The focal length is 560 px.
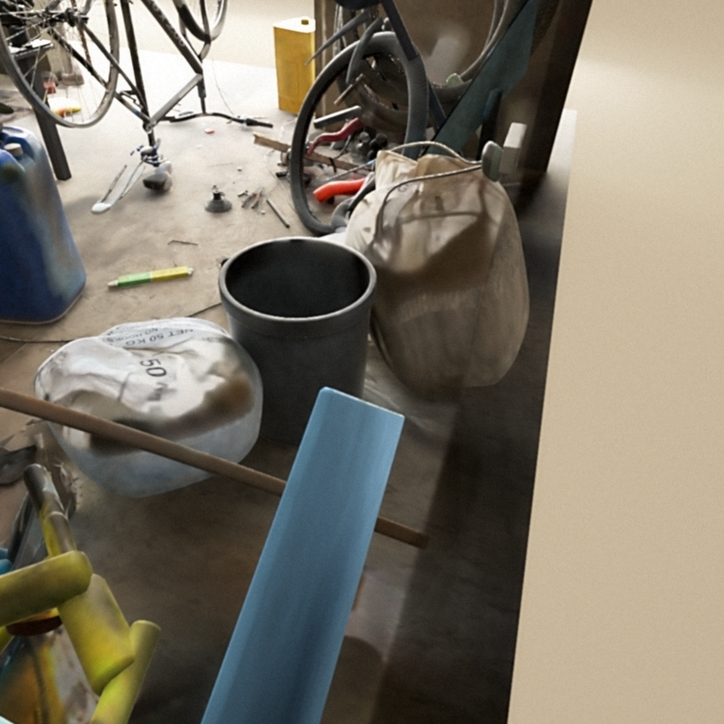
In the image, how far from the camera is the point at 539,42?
66.78 inches

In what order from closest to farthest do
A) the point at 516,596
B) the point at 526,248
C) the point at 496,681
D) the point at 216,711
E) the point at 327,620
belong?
the point at 216,711 → the point at 327,620 → the point at 496,681 → the point at 516,596 → the point at 526,248

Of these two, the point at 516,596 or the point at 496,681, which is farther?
the point at 516,596

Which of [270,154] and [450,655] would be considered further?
[270,154]

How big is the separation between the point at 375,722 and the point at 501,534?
41.6 centimetres

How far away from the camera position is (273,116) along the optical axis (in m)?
2.896

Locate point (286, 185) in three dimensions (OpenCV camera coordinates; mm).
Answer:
(-305, -713, 2271)

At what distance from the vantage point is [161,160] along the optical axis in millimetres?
2146

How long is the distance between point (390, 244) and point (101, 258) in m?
1.075

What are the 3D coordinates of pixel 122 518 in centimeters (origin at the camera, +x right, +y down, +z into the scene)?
(-46.8, 30.7, 108.4)

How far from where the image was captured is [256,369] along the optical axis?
109.6 centimetres

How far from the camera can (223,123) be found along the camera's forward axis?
2790 mm

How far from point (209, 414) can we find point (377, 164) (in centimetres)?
82.8

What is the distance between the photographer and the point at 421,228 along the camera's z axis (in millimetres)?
1197

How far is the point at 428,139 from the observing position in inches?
102.51

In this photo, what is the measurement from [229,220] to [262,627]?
6.257 ft

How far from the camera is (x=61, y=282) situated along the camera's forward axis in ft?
4.945

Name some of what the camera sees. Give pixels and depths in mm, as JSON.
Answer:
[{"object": "dark teal panel", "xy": [500, 68], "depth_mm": 1538}, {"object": "long brown rod", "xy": [50, 414], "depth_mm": 774}, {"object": "black tyre", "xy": [313, 97], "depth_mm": 2012}]
